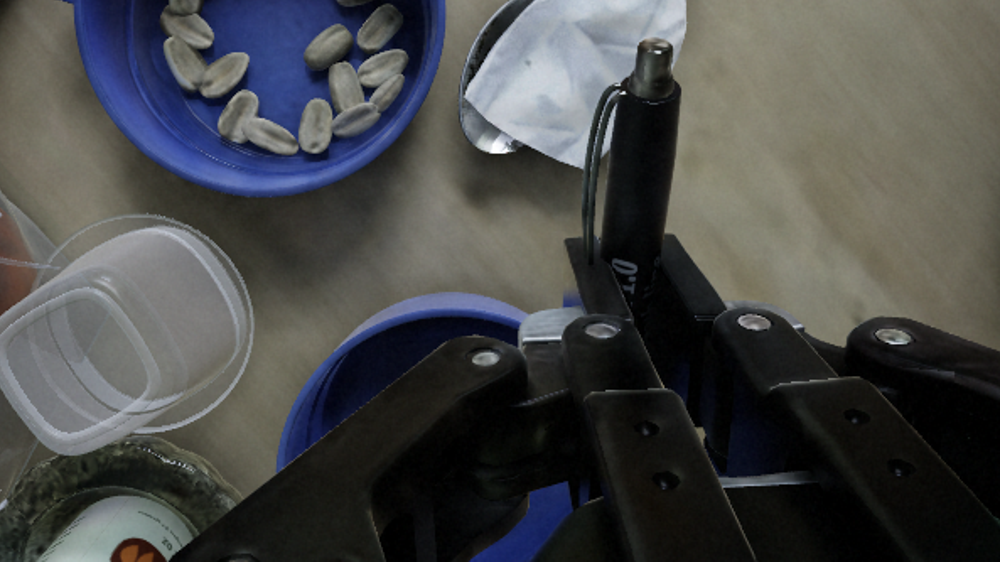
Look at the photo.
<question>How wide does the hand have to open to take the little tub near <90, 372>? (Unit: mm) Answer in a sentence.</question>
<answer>The physical width of the little tub near <90, 372> comes out to 77 mm.</answer>
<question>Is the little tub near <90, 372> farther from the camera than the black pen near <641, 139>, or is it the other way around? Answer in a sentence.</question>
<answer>Between the little tub near <90, 372> and the black pen near <641, 139>, the object deeper in the scene is the little tub.</answer>
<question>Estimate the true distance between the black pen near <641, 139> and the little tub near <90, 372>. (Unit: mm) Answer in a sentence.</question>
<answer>distance from the black pen near <641, 139> to the little tub near <90, 372> is roughly 179 mm</answer>
